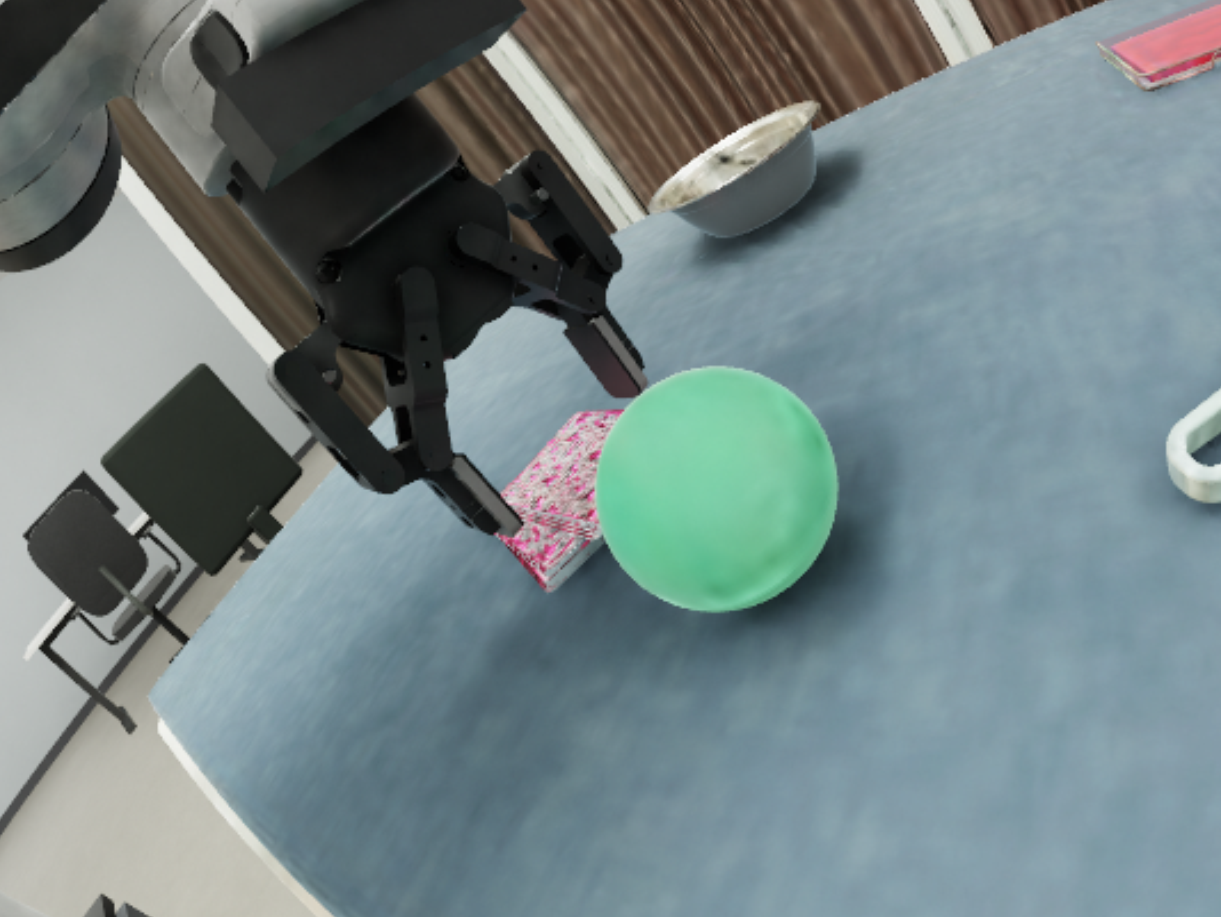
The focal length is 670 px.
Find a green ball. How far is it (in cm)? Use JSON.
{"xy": [673, 501], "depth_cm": 14.3}
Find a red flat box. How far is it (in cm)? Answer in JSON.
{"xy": [1135, 51], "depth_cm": 21.2}
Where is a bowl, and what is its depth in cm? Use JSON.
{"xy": [746, 174], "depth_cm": 36.0}
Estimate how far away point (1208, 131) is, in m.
0.15
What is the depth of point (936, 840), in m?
0.09
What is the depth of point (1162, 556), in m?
0.09
